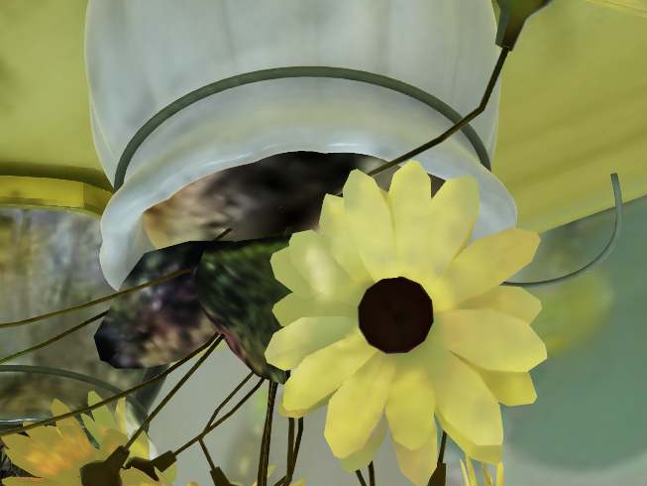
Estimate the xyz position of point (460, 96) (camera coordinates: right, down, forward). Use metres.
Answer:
(0.027, -0.028, 0.175)

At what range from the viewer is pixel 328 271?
0.120m

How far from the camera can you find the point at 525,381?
4.33 inches

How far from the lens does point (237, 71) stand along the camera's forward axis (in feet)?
0.532

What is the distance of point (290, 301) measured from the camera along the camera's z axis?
0.121m

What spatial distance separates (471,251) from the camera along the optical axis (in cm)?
11.0

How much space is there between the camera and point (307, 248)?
0.121 m

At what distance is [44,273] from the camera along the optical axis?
261 millimetres

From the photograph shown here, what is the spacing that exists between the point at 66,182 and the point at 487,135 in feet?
0.473

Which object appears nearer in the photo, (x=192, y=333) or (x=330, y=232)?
(x=330, y=232)

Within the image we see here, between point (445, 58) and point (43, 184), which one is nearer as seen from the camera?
point (445, 58)

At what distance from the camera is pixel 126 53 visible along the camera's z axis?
17.6 centimetres

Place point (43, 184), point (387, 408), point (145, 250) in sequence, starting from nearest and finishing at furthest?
1. point (387, 408)
2. point (145, 250)
3. point (43, 184)

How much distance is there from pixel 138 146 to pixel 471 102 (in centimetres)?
6.5

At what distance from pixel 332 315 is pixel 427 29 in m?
0.073

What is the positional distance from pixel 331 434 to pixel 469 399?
17 mm

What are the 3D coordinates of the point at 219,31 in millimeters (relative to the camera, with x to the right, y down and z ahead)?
(-19, -39, 164)
